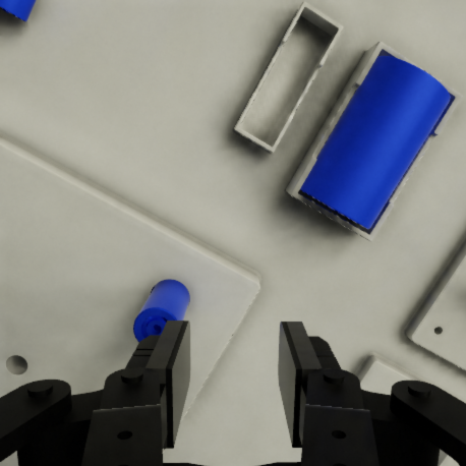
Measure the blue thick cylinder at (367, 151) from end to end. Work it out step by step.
True size ≈ 5.8 cm
Opposite edges: (332, 209), (420, 68)
Size in pixels = √((420 − 332)² + (209 − 68)²) = 166 px
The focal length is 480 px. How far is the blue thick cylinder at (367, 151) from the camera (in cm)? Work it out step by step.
Distance from the camera = focal length × true size / size in pixels = 480 × 5.8 / 166 = 16.8 cm
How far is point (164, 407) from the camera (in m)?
0.116
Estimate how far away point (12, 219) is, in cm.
19.2
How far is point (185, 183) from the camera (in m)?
0.206
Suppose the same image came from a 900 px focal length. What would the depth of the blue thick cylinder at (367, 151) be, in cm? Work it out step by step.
Distance from the camera = focal length × true size / size in pixels = 900 × 5.8 / 166 = 31.4 cm
